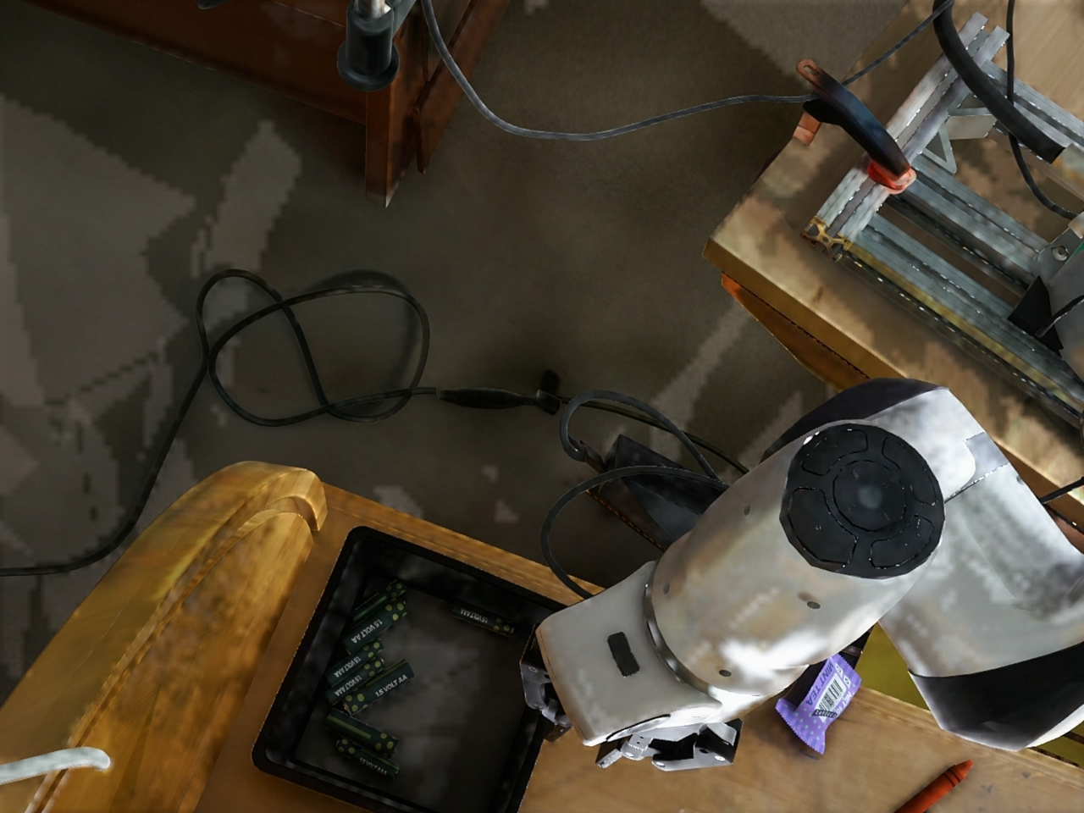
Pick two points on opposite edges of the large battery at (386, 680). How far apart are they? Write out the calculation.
Real size ≈ 5.1 cm
Endpoints: (344, 707), (410, 666)
Size in the image = √((410 - 344)² + (707 - 666)²) = 78 px
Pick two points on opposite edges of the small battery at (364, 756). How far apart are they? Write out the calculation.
Real size ≈ 4.4 cm
Endpoints: (337, 742), (396, 773)
Size in the image = √((396 - 337)² + (773 - 742)²) = 67 px
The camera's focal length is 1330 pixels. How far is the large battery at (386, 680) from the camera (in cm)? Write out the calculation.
Depth = focal length · real size / size in the image = 1330 · 5.1 / 78 = 87.0 cm
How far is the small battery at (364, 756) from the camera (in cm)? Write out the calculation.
Depth = focal length · real size / size in the image = 1330 · 4.4 / 67 = 87.3 cm
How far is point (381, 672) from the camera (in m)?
0.901
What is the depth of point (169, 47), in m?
1.956
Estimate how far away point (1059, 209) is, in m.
1.048
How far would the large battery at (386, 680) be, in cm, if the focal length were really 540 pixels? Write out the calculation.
Depth = focal length · real size / size in the image = 540 · 5.1 / 78 = 35.3 cm
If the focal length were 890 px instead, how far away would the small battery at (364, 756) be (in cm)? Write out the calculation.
Depth = focal length · real size / size in the image = 890 · 4.4 / 67 = 58.4 cm
